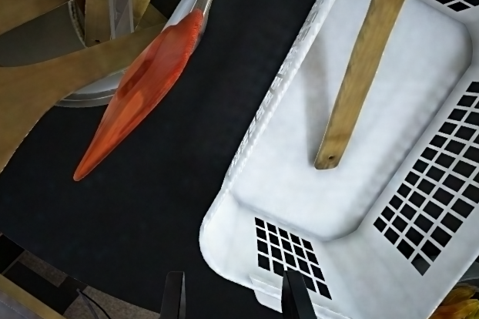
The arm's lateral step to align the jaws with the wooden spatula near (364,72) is 11 cm to the right.
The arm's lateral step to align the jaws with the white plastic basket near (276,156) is 6 cm to the right.
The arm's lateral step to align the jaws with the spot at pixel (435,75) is 21 cm to the right.
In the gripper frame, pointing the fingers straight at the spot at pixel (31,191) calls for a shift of 21 cm to the left and 7 cm down.
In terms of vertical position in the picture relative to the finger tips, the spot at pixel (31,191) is further up.
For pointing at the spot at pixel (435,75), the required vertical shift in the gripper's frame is up.
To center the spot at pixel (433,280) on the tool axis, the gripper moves 17 cm to the right and 9 cm down.
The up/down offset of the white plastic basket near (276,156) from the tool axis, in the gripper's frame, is 3 cm down.
